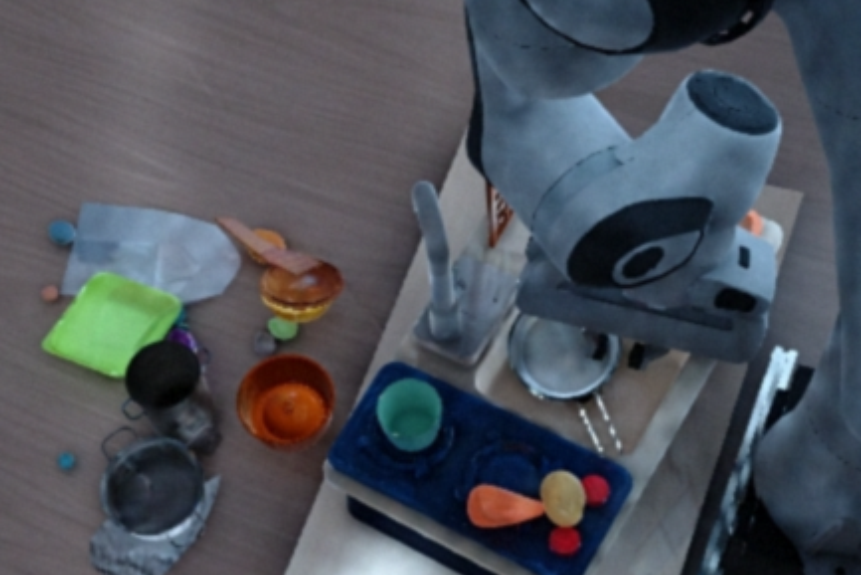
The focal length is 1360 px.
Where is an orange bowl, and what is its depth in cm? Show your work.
Location: (253, 384)
Edge pixels: (236, 402), (334, 402)
Size in pixels = 334 − 236 = 98 px
True size ≈ 9.5 cm
Depth = focal length × true size ÷ size in pixels = 1360 × 9.5 ÷ 98 = 131.8 cm
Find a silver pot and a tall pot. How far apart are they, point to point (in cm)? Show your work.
Silver pot: pixel (164, 504), depth ≈ 130.6 cm
Tall pot: pixel (185, 410), depth ≈ 126.7 cm
Offset across the image ≈ 9.1 cm
Depth offset = 130.6 − 126.7 = 3.9 cm
Distance = √(offset across the image² + depth offset²) = √(9.1² + 3.9²) = 9.9 cm
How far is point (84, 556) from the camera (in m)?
1.30
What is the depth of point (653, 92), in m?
1.39
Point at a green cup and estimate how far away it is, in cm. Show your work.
Location: (420, 410)
Edge pixels: (408, 378), (408, 451)
Size in pixels = 451 − 378 = 73 px
True size ≈ 6.1 cm
Depth = focal length × true size ÷ size in pixels = 1360 × 6.1 ÷ 73 = 113.6 cm
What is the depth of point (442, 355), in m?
1.20
